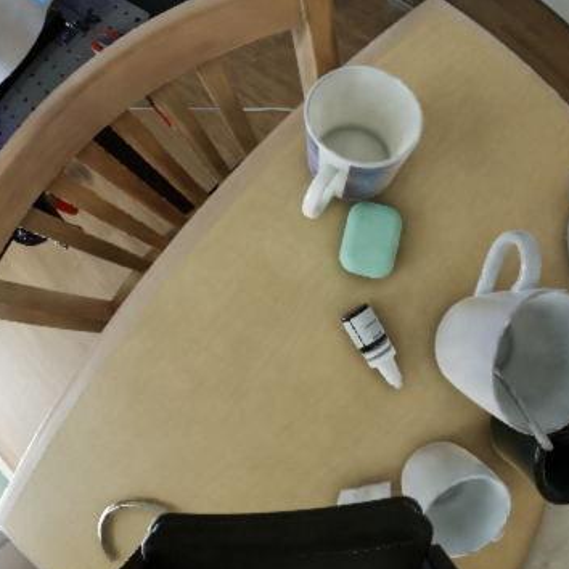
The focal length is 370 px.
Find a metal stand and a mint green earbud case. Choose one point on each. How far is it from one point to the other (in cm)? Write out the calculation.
Metal stand: pixel (105, 542), depth ≈ 31.4 cm
Mint green earbud case: pixel (368, 256), depth ≈ 28.2 cm
Gap in the image plane ≈ 40.7 cm
Depth gap = 31.4 − 28.2 = 3.2 cm
Distance = √(gap in the image plane² + depth gap²) = √(40.7² + 3.2²) = 40.8 cm
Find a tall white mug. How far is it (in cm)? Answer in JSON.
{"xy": [547, 352], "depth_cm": 23.8}
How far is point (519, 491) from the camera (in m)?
0.300
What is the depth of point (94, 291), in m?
1.113
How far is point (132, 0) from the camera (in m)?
0.306
